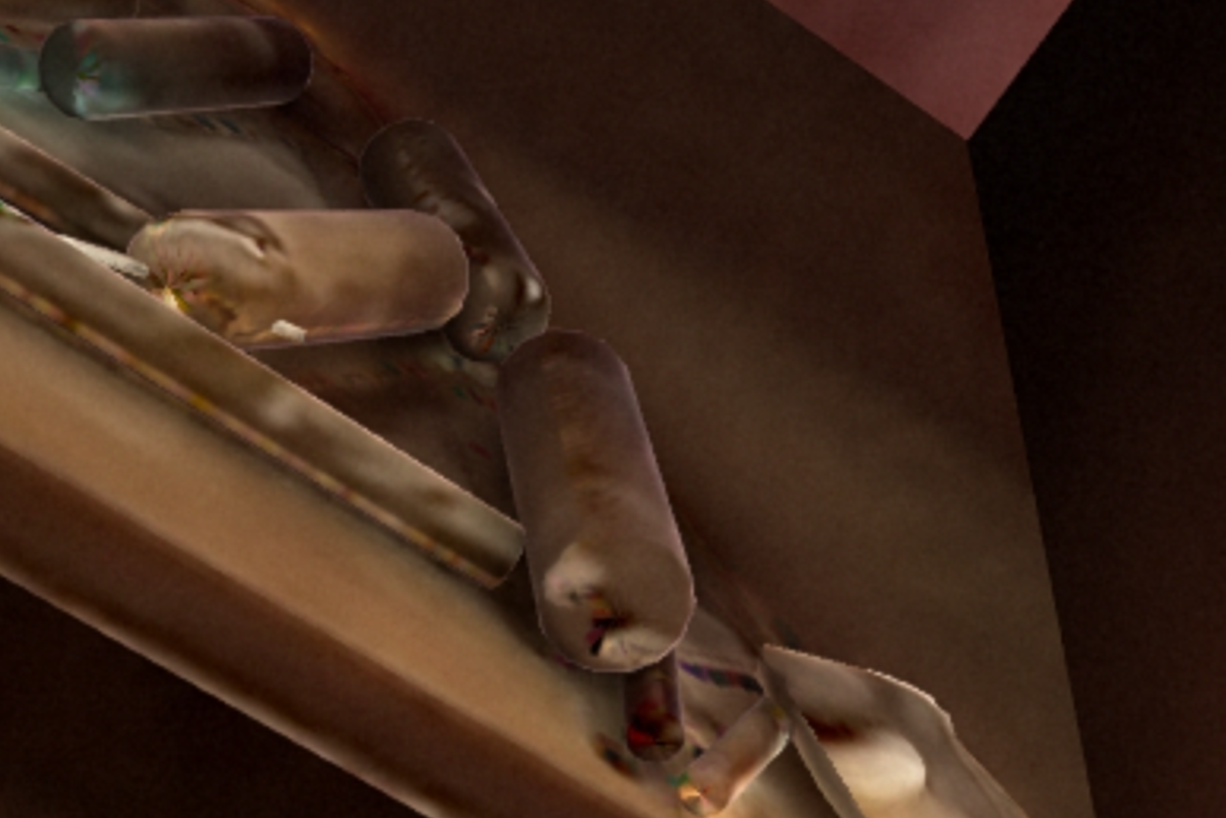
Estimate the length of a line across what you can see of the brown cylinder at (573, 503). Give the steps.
Physical size ≈ 2.6 cm
Endpoints: (517, 515), (665, 485)
Size in the image = sqrt((665 - 517)^2 + (515 - 485)^2) = 151 px
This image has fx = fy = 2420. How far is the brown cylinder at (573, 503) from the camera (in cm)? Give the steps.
Depth = focal length * physical size / size in the image = 2420 * 2.6 / 151 = 41.7 cm
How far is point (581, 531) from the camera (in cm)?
38.7
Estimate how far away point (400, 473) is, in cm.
39.1
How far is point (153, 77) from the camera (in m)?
0.448
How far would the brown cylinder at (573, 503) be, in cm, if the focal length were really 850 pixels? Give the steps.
Depth = focal length * physical size / size in the image = 850 * 2.6 / 151 = 14.6 cm
